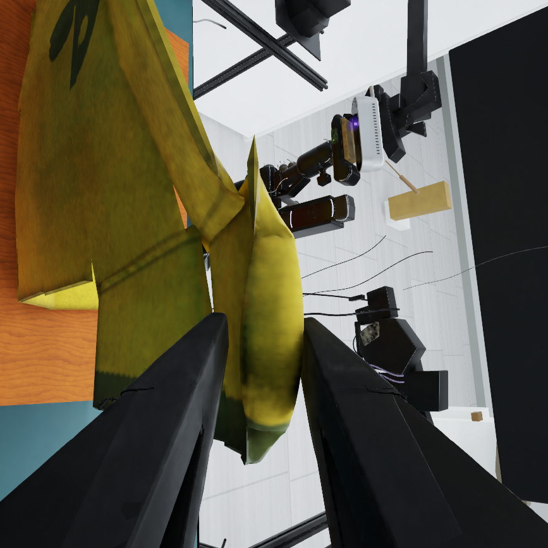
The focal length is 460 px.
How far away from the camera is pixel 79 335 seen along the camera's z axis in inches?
16.48

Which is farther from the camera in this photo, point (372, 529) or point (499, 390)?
point (499, 390)

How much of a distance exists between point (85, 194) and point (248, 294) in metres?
0.153

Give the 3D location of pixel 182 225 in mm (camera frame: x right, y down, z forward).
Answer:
(-32, -17, 162)

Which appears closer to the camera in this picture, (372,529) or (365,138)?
(372,529)

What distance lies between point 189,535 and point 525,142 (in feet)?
2.766

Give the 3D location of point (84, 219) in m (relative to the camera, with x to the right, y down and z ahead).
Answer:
(-0.093, -0.027, 0.225)

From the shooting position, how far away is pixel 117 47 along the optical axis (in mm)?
167

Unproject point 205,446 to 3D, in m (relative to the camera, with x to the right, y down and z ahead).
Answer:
(-0.013, 0.033, 0.087)

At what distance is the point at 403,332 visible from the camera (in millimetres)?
708

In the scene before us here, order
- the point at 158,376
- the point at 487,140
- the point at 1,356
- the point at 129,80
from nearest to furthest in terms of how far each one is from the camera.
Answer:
the point at 158,376 → the point at 129,80 → the point at 1,356 → the point at 487,140

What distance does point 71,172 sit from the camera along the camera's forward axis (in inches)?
9.17

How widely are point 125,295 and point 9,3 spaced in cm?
38.6

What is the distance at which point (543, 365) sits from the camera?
27.83 inches

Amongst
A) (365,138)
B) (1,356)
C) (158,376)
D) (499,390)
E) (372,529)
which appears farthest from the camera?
(499,390)

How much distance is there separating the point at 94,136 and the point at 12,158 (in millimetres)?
242

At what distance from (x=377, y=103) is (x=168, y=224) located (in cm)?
41.5

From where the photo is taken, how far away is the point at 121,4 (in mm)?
133

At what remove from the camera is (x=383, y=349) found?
72.4 cm

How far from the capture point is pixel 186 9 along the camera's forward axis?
0.757 m

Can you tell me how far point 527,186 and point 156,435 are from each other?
2.700 feet

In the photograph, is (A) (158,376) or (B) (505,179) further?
(B) (505,179)

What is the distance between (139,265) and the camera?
0.182m
